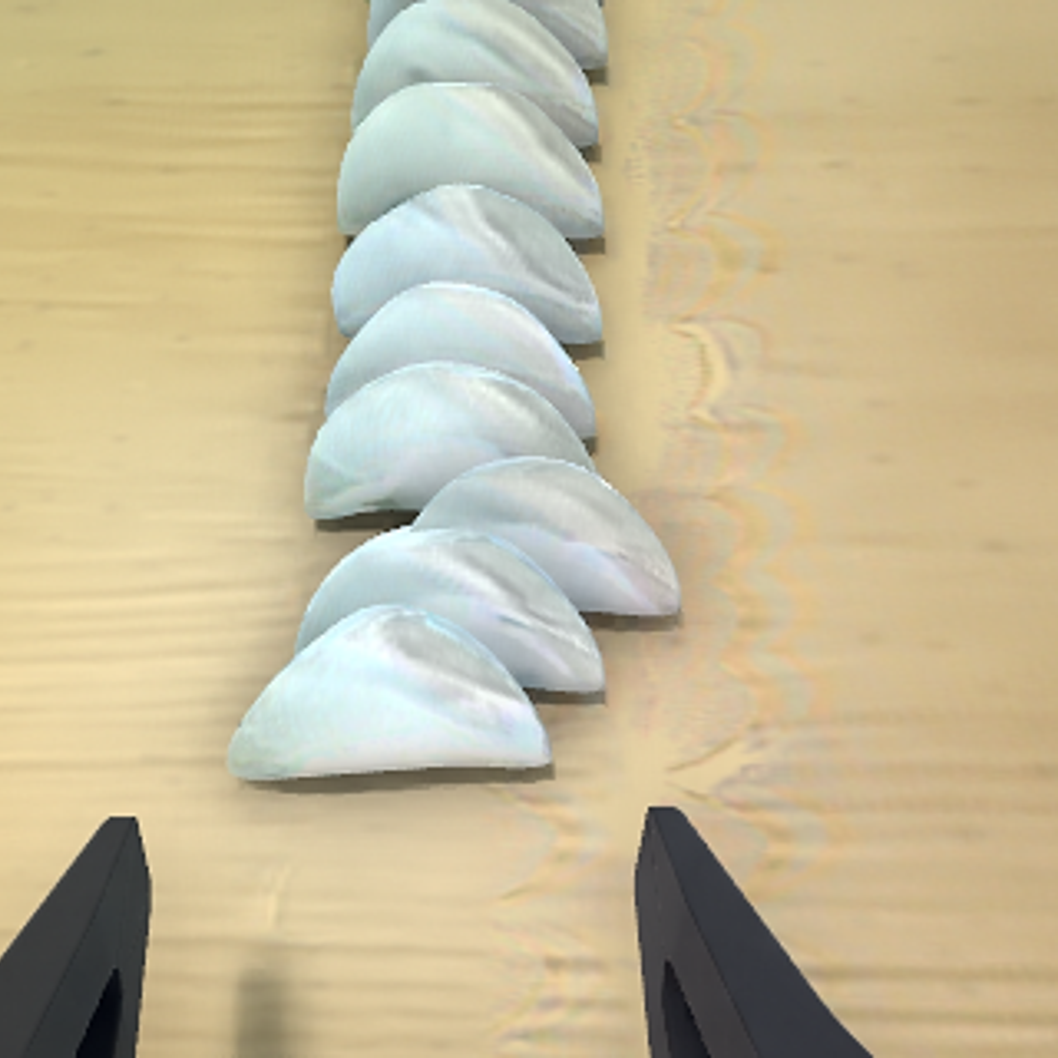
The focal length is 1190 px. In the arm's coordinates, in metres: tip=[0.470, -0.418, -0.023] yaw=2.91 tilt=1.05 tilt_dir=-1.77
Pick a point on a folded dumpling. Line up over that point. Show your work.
Folded dumpling: pixel (424, 676)
Where the gripper would land: (407, 881)
Offset right in the picture ≈ 0.003 m
Offset up in the picture ≈ 0.025 m
Picture right, in the arm's axes = (cos(yaw), sin(yaw)) = (cos(2.91), sin(2.91)) = (-0.973, 0.230)
Picture up, in the arm's axes = (-sin(yaw), cos(yaw)) = (-0.230, -0.973)
Move = offset right × picture right + offset up × picture up = 0.003 × (-0.973, 0.230) + 0.025 × (-0.230, -0.973) = (-0.009, -0.024) m
Target = tip + move = (0.470, -0.418) + (-0.009, -0.024) = (0.461, -0.442) m
Distance to move = √((-0.009)² + (-0.024)²) = 0.026 m
Lined up to begin with (within 0.02 m)? 0.026 ≥ 0.02, so no
